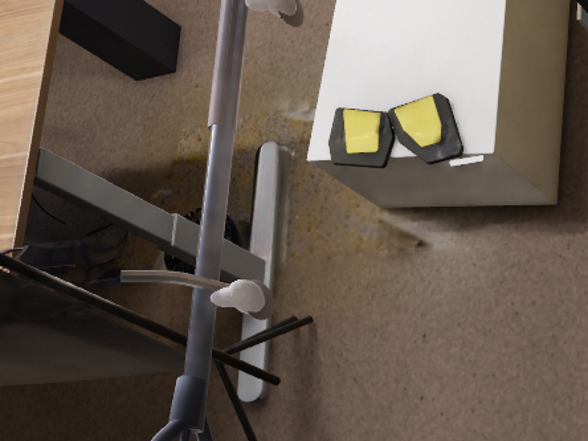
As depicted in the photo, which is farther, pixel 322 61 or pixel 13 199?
pixel 322 61

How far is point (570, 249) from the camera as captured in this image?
3018 millimetres

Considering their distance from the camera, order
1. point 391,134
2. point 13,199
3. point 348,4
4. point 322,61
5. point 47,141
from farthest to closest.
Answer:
1. point 47,141
2. point 322,61
3. point 348,4
4. point 391,134
5. point 13,199

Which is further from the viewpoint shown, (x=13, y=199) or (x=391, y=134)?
(x=391, y=134)

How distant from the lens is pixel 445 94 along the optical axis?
293.9 centimetres

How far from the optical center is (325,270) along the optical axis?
11.041 feet

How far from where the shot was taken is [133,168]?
3840mm

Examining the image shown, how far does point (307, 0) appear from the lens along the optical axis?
368.1 cm

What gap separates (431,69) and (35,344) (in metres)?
1.00

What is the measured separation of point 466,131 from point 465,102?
0.07 m

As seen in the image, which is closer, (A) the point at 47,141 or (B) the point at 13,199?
(B) the point at 13,199

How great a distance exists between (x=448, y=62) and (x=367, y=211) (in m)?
0.52

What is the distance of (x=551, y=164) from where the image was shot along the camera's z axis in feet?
10.04

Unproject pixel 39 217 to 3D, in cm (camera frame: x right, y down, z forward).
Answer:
(-72.0, -0.7, 398.6)

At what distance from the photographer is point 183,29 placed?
3.91m

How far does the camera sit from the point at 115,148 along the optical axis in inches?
153.64

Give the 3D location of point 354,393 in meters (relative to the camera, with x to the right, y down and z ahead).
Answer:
(0.138, 0.397, 3.206)

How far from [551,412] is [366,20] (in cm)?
94.8

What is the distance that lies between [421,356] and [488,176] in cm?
44.8

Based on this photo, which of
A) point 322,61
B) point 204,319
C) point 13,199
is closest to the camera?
point 204,319

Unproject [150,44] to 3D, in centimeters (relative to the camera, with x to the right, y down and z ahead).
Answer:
(-38.5, -47.2, 378.6)

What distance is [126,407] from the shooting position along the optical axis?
357.6cm

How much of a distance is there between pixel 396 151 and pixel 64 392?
126.5 centimetres
